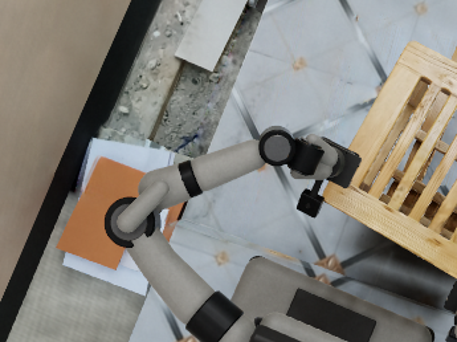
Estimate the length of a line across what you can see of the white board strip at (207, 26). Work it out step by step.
Actual size ≈ 11.5 cm
Endpoints: (192, 18), (229, 37)
Size in the image = √((229 − 192)² + (37 − 18)²) = 42 px
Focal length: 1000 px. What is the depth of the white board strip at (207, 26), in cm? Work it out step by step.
Depth = focal length × actual size ÷ size in the image = 1000 × 11.5 ÷ 42 = 273.8 cm
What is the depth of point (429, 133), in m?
2.010
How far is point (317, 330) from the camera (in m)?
1.814
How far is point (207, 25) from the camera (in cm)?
276.1
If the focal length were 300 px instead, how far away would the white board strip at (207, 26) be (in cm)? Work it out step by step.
Depth = focal length × actual size ÷ size in the image = 300 × 11.5 ÷ 42 = 82.1 cm
